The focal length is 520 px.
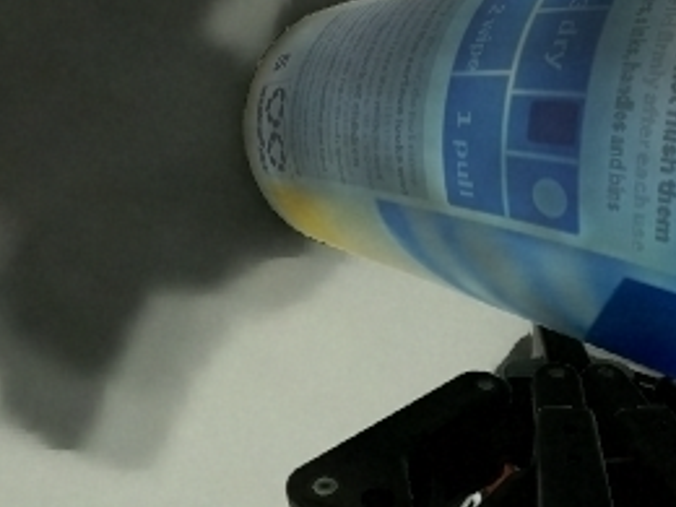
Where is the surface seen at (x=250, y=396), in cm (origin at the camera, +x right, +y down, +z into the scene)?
(-4.0, 6.2, 22.5)

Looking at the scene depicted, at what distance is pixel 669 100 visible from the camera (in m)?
0.064

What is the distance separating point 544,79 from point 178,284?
0.156 m

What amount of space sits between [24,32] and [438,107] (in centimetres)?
14.3

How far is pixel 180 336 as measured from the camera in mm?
202

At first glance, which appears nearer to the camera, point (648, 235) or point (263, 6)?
point (648, 235)

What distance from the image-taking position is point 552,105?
8.2 centimetres

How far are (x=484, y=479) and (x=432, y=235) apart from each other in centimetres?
6.0

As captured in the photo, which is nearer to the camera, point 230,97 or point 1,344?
point 1,344

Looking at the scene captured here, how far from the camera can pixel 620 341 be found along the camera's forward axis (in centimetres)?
9.2

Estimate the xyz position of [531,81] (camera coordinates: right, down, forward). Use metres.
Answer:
(0.033, -0.032, 0.086)

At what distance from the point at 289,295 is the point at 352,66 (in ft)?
0.378

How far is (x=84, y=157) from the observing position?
170mm

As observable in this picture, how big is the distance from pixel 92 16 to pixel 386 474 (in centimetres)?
17.2

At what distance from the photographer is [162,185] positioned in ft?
0.615

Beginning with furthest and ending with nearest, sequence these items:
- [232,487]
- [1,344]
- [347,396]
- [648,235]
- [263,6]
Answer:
1. [347,396]
2. [232,487]
3. [263,6]
4. [1,344]
5. [648,235]

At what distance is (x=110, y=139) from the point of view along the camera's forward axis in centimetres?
17.3

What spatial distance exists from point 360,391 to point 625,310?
19.0 centimetres

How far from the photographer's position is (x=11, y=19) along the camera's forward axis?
0.144 m

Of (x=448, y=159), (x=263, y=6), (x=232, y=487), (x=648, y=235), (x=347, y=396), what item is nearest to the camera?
(x=648, y=235)

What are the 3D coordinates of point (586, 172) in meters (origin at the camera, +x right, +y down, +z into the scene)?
(0.040, -0.014, 0.078)

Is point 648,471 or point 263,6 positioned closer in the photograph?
point 648,471

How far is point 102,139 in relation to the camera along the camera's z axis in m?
0.172
